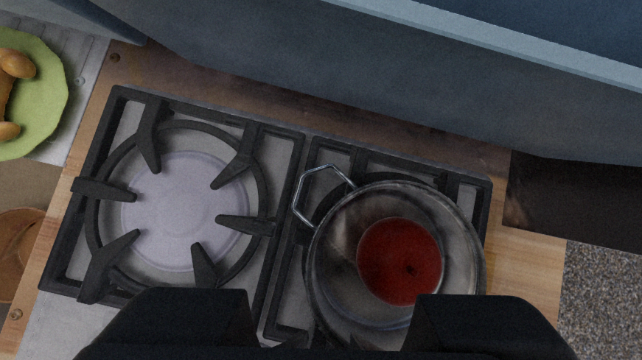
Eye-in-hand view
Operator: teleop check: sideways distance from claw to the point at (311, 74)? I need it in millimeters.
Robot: 8 millimeters left
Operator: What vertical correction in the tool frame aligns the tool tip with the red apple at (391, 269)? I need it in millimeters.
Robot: 35 millimeters up
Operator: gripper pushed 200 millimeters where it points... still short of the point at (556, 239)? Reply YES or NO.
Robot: NO
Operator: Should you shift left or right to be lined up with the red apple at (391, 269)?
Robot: Right
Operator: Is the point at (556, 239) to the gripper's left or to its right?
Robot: Right
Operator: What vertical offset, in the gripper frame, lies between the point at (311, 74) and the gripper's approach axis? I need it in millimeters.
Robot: 129 millimeters up
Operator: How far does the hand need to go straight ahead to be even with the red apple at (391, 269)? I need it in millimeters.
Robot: 8 millimeters
